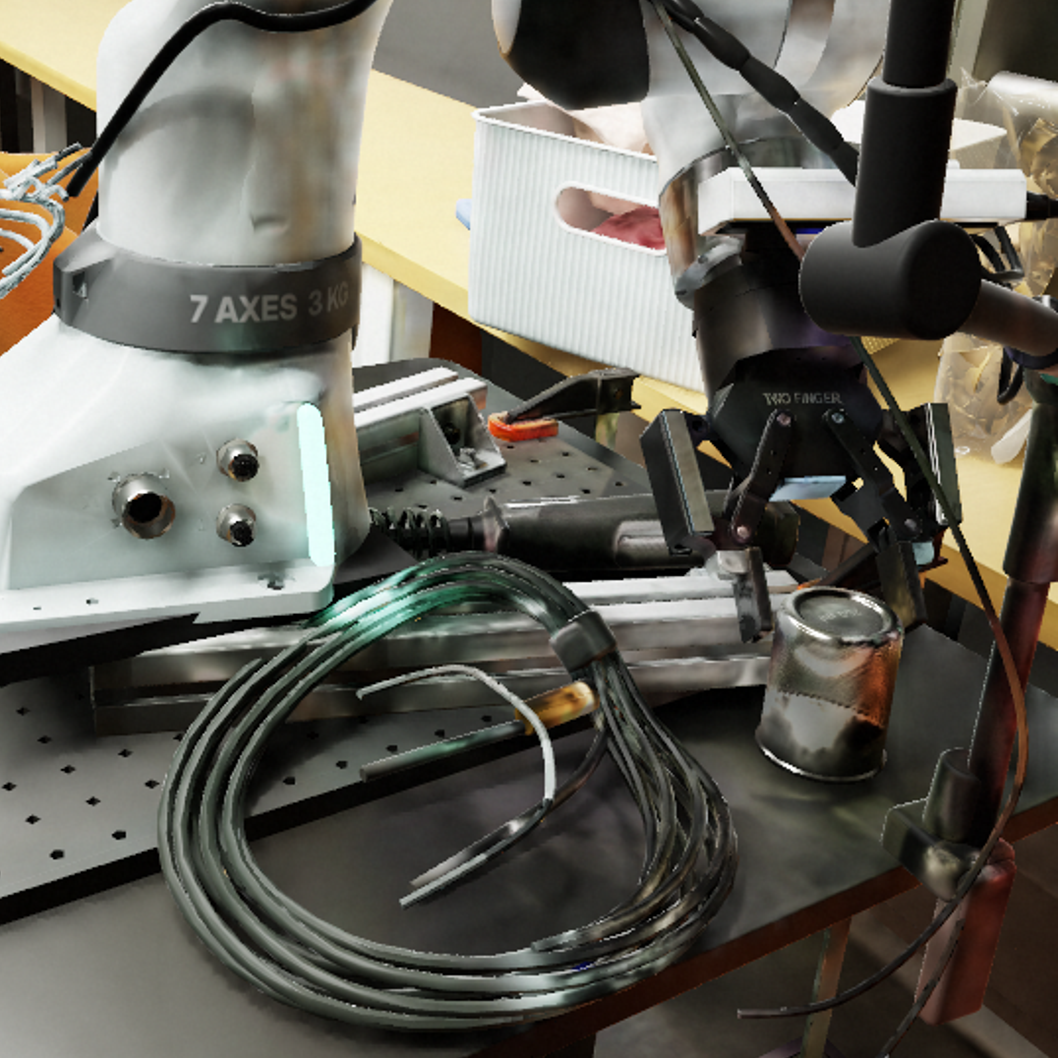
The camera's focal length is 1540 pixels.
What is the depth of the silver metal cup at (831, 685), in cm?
68.7
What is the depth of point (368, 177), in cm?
165.5
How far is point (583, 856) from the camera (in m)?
0.62
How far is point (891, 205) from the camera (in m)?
0.36
